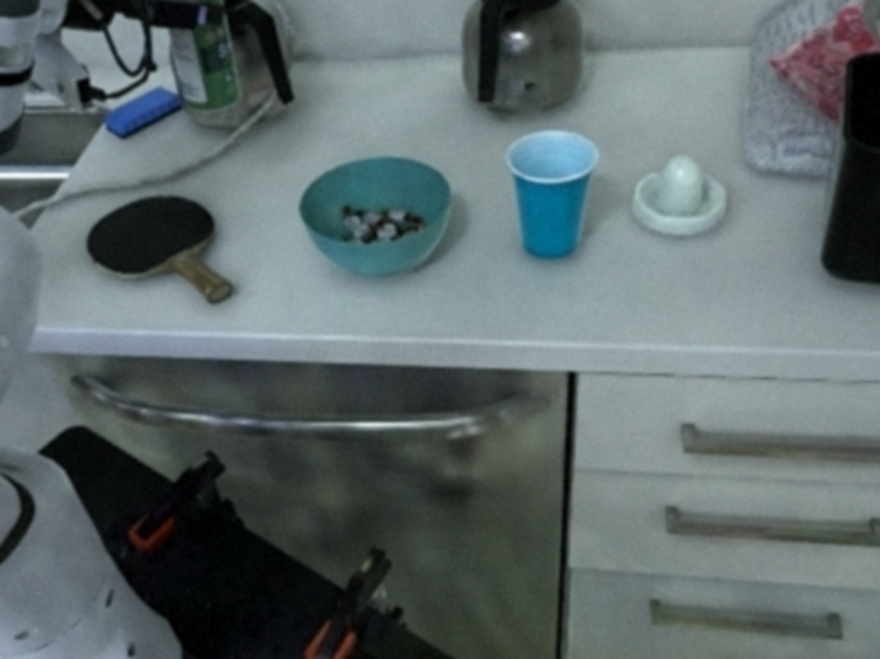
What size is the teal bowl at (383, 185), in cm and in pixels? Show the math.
True size ≈ 16.8 cm
Endpoints: (301, 217), (447, 217)
Apparent size = 447 - 301 = 146 px
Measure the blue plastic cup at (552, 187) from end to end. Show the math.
True size ≈ 13.8 cm
Endpoints: (552, 131), (552, 259)
Apparent size = 259 - 131 = 128 px
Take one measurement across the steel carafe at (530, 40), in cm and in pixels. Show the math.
True size ≈ 16.0 cm
Endpoints: (460, 40), (584, 40)
Apparent size = 584 - 460 = 124 px
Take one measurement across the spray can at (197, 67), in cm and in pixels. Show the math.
True size ≈ 6.3 cm
Endpoints: (178, 72), (233, 59)
Apparent size = sqrt((233 - 178)^2 + (72 - 59)^2) = 57 px
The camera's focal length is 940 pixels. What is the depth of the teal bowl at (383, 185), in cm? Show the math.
Distance = focal length * true size / apparent size = 940 * 16.8 / 146 = 108.2 cm
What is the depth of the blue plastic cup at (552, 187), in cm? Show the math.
Distance = focal length * true size / apparent size = 940 * 13.8 / 128 = 101.3 cm
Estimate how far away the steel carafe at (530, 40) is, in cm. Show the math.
Distance = focal length * true size / apparent size = 940 * 16.0 / 124 = 121.3 cm
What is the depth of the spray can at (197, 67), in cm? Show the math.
Distance = focal length * true size / apparent size = 940 * 6.3 / 57 = 103.9 cm
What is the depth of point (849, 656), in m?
1.28
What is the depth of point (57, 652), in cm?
59.4
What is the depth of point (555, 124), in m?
1.23
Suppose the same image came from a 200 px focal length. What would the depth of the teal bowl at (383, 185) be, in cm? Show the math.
Distance = focal length * true size / apparent size = 200 * 16.8 / 146 = 23.0 cm
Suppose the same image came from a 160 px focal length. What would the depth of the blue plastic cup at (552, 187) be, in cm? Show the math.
Distance = focal length * true size / apparent size = 160 * 13.8 / 128 = 17.2 cm
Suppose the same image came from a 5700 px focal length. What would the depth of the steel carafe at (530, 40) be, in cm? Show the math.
Distance = focal length * true size / apparent size = 5700 * 16.0 / 124 = 735.5 cm
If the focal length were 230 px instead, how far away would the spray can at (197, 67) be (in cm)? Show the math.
Distance = focal length * true size / apparent size = 230 * 6.3 / 57 = 25.4 cm
